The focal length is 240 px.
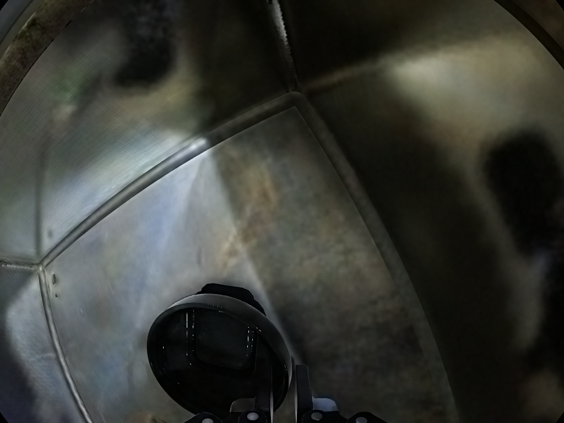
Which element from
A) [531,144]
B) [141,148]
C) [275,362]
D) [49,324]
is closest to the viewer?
[531,144]

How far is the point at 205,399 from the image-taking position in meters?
0.128

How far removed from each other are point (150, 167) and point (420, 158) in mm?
189

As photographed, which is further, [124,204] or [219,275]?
[124,204]

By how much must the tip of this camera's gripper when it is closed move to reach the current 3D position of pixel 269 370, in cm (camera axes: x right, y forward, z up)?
(-0.8, -0.8, 1.1)

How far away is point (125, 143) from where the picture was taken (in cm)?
13.7

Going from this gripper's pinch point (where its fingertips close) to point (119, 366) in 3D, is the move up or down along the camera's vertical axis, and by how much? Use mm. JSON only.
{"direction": "down", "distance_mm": 52}

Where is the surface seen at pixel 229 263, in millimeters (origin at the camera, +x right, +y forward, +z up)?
(-36, 158, -36)

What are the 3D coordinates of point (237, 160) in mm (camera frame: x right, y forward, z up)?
(-33, 171, 38)

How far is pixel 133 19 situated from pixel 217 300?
6.03 inches

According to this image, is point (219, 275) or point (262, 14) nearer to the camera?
point (262, 14)

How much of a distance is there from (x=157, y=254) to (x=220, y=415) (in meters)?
0.131

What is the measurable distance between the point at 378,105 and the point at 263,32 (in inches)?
3.37

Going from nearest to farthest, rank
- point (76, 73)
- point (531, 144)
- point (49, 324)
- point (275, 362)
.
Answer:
point (531, 144) < point (76, 73) < point (275, 362) < point (49, 324)

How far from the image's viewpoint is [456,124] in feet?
0.135

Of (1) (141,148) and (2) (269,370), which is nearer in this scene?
(2) (269,370)

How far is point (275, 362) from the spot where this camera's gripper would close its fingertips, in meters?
0.013

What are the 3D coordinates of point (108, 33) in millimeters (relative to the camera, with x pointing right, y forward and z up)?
(-80, 67, 82)

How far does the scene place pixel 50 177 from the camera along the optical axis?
11.7cm

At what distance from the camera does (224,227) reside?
0.163 metres

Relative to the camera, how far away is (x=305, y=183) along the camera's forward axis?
15.7 cm

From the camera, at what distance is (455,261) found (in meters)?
0.066

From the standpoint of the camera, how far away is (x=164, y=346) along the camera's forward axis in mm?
136

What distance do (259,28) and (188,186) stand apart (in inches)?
4.87

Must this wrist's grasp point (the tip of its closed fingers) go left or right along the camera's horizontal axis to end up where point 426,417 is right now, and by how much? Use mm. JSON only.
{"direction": "right", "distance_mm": 103}

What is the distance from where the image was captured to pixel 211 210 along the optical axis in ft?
0.549

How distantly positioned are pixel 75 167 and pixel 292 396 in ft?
0.734
